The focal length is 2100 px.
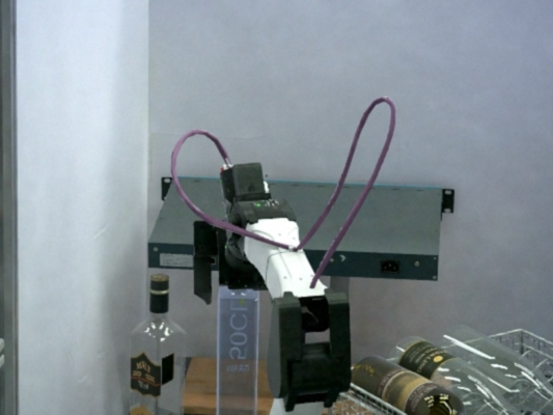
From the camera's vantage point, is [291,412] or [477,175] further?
[477,175]

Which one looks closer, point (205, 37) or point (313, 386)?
point (313, 386)

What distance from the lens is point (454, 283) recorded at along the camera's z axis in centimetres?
347.8

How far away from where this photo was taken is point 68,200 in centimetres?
296.6

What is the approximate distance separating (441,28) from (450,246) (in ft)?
1.20

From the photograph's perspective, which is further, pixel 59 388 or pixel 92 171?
pixel 92 171

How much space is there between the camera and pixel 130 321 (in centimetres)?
342.6

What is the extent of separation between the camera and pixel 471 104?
3386mm

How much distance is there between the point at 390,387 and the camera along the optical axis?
2988mm

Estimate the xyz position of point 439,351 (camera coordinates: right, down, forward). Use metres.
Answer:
(0.239, 0.211, 3.081)

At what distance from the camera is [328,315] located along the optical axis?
258.4cm

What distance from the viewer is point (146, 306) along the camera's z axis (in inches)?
139.79

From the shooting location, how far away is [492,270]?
3.46 m

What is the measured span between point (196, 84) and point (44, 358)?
0.75m

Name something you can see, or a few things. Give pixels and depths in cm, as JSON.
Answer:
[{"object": "white wire rack", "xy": [548, 357], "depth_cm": 322.7}, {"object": "clear liquor bottle", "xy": [161, 396], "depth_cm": 310.1}]

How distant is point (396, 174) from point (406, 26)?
0.25m

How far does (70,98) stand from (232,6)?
0.51 metres

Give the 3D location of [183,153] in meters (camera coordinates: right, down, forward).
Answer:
(-0.154, -0.090, 3.466)
